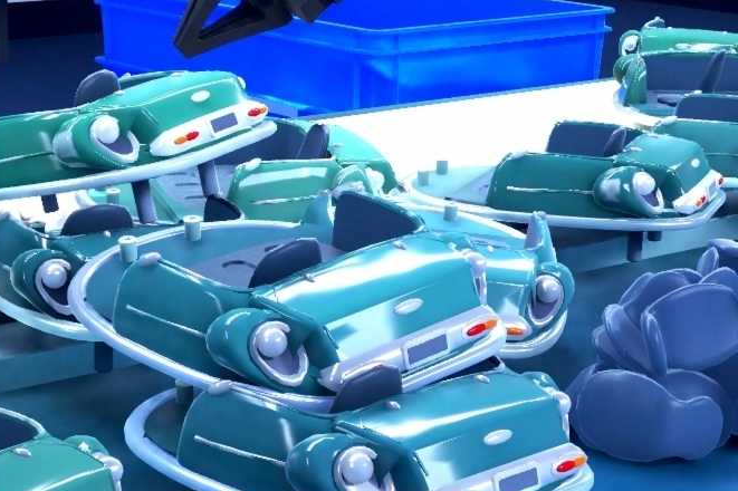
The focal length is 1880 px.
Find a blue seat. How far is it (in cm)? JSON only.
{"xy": [628, 412], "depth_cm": 83.2}
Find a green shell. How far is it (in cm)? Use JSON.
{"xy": [135, 109], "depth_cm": 91.2}
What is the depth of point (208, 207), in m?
0.979
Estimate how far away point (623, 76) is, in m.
1.480
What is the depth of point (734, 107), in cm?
129.9
